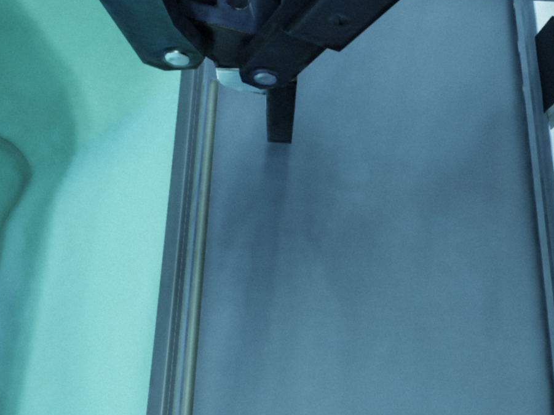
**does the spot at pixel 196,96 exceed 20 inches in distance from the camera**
Nope.

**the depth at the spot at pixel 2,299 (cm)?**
31.7 centimetres.

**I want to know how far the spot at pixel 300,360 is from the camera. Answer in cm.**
15.8 centimetres.

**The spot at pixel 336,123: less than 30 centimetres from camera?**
Yep.

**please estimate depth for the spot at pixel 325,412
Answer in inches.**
5.9 inches.

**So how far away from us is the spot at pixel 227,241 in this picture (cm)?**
18.4 centimetres.

